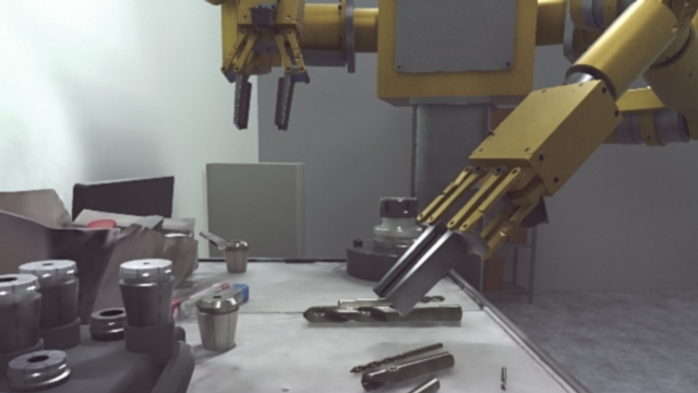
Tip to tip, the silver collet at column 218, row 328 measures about 42 mm.
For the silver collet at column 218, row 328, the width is 28 mm.
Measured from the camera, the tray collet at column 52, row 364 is 240 mm away.
